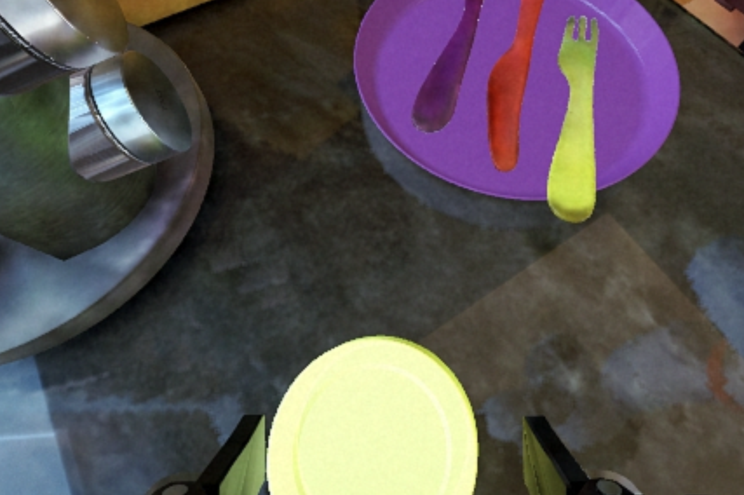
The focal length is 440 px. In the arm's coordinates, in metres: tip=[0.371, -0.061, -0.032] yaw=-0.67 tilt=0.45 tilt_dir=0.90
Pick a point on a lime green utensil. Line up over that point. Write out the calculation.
Lime green utensil: at (577, 67)
Spot straight below the gripper: (395, 420)
Gap right in the image ≈ 0.107 m
Gap up in the image ≈ 0.187 m
Image right, in the arm's axes = (cos(yaw), sin(yaw)) = (cos(-0.67), sin(-0.67)) = (0.784, -0.621)
Image up, in the arm's axes = (-sin(yaw), cos(yaw)) = (0.621, 0.784)
Move = gap right × image right + gap up × image up = 0.107 × (0.784, -0.621) + 0.187 × (0.621, 0.784) = (0.200, 0.080) m
Target = tip + move = (0.371, -0.061) + (0.200, 0.080) = (0.571, 0.019) m
Length of the move = √(0.200² + 0.080²) = 0.215 m
Already lined up (within 0.02 m)? 0.215 ≥ 0.02, so no
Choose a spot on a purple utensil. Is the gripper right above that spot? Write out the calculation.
Purple utensil: at (438, 91)
Spot straight below the gripper: (395, 420)
Gap right in the image ≈ 0.023 m
Gap up in the image ≈ 0.172 m
Image right, in the arm's axes = (cos(yaw), sin(yaw)) = (cos(-0.67), sin(-0.67)) = (0.784, -0.621)
Image up, in the arm's axes = (-sin(yaw), cos(yaw)) = (0.621, 0.784)
Move = gap right × image right + gap up × image up = 0.023 × (0.784, -0.621) + 0.172 × (0.621, 0.784) = (0.125, 0.121) m
Target = tip + move = (0.371, -0.061) + (0.125, 0.121) = (0.496, 0.060) m
Length of the move = √(0.125² + 0.121²) = 0.174 m
Lined up (within 0.02 m)? 0.174 ≥ 0.02, so no
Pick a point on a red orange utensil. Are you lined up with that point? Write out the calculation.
Red orange utensil: at (500, 89)
Spot straight below the gripper: (395, 420)
Gap right in the image ≈ 0.060 m
Gap up in the image ≈ 0.172 m
Image right, in the arm's axes = (cos(yaw), sin(yaw)) = (cos(-0.67), sin(-0.67)) = (0.784, -0.621)
Image up, in the arm's axes = (-sin(yaw), cos(yaw)) = (0.621, 0.784)
Move = gap right × image right + gap up × image up = 0.060 × (0.784, -0.621) + 0.172 × (0.621, 0.784) = (0.154, 0.098) m
Target = tip + move = (0.371, -0.061) + (0.154, 0.098) = (0.525, 0.037) m
Length of the move = √(0.154² + 0.098²) = 0.183 m
Lined up (within 0.02 m)? 0.183 ≥ 0.02, so no
